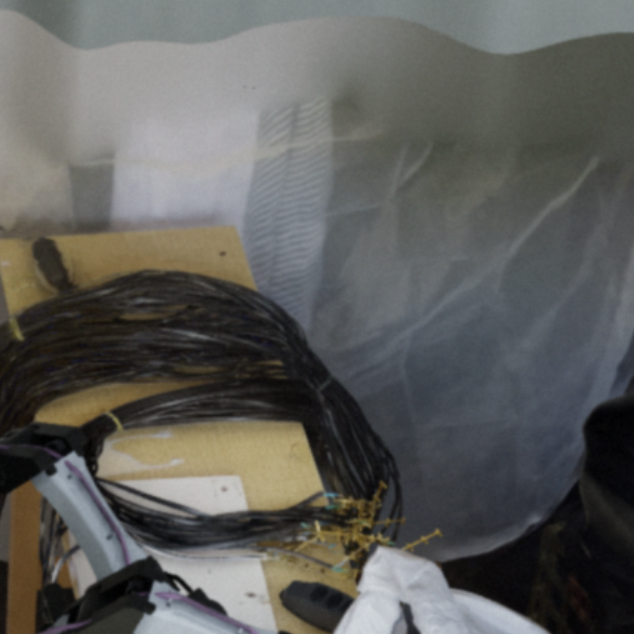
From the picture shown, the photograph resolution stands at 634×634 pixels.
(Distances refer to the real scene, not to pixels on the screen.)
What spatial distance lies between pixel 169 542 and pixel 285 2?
103.9 centimetres

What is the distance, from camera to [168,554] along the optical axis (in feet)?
13.940

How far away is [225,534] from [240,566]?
0.187 ft

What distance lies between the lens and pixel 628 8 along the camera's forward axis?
4.936 m

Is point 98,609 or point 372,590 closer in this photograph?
point 98,609

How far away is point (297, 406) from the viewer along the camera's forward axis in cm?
456.3

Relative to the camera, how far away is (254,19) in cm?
486.3

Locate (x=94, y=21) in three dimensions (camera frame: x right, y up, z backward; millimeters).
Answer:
(-355, 471, -4748)

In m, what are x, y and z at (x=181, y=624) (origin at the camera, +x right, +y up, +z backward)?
(-0.166, -0.376, -3.645)

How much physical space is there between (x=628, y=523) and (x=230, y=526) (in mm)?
875

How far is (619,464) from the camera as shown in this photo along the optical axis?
4807mm

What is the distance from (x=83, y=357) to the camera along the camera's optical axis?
15.006 ft

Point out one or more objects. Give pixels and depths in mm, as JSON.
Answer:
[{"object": "ragged dark curled strip", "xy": [52, 274], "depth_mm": 4772}, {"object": "large black cable bundles", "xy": [267, 331], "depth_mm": 4665}]

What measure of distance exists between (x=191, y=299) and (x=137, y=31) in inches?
17.94

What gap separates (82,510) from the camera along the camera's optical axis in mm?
3897

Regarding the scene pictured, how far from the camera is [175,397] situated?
450.3 centimetres

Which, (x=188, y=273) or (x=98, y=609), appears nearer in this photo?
(x=98, y=609)

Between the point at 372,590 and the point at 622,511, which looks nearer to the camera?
the point at 372,590
